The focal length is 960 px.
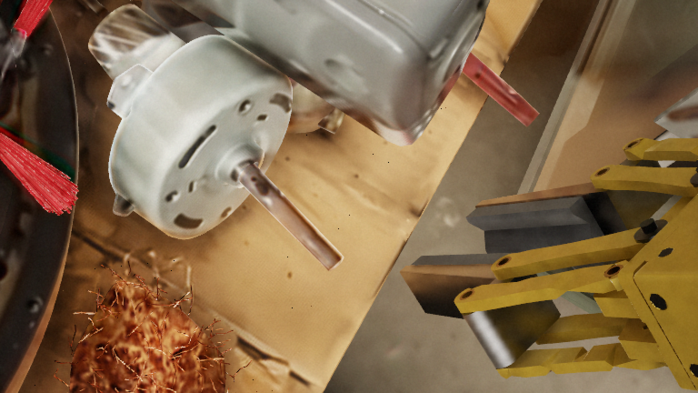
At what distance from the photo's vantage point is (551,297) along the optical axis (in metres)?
0.285

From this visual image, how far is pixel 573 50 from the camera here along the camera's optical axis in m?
1.107

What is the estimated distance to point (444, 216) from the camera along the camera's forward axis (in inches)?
38.27

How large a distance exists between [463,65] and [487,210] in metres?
0.069

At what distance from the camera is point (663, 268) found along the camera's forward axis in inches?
9.59

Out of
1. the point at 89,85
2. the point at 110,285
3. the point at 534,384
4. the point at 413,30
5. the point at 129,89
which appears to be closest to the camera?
the point at 413,30

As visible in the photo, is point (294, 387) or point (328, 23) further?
point (294, 387)

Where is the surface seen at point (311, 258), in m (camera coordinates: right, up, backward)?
(-0.017, -0.028, -0.428)

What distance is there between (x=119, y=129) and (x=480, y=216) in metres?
0.150

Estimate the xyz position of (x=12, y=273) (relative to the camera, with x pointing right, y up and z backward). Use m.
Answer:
(-0.114, -0.026, -0.326)

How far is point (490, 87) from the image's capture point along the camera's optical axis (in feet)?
1.572

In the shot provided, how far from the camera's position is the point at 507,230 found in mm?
398

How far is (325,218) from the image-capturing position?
0.438 m

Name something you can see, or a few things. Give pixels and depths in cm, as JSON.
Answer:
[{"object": "small silver motor", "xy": [207, 121], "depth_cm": 34.5}, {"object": "flat red strip", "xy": [485, 83], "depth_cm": 47.9}]

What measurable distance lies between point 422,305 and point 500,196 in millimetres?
622

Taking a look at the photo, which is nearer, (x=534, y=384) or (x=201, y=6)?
(x=201, y=6)

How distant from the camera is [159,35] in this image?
0.399 metres

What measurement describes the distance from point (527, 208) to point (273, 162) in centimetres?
12.6
